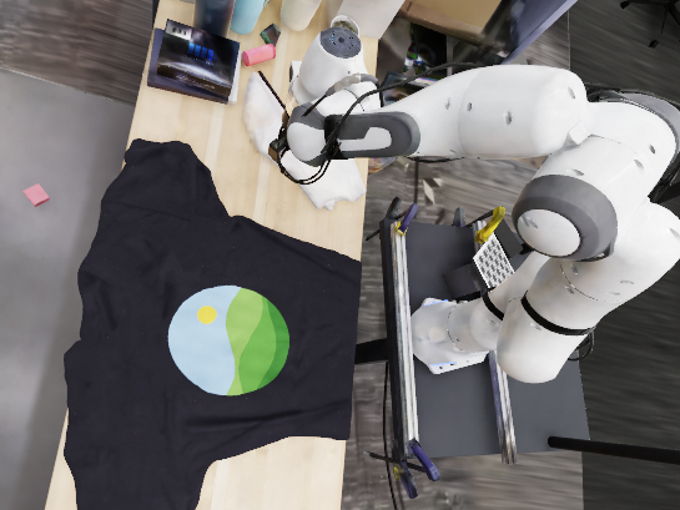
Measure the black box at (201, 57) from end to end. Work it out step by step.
Physical size ~ 17.5 cm
Edge pixels: (161, 46), (235, 68)
Size in the image = sqrt((235 - 161)**2 + (68 - 46)**2) = 77 px
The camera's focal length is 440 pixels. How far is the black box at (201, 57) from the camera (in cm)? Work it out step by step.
Distance from the camera = focal length * physical size / size in the image = 440 * 17.5 / 77 = 100.0 cm
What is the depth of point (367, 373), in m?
2.147
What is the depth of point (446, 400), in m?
1.092
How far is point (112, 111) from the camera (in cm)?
207.1
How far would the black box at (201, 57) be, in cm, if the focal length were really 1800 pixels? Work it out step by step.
Distance from the camera = focal length * physical size / size in the image = 1800 * 17.5 / 77 = 409.1 cm
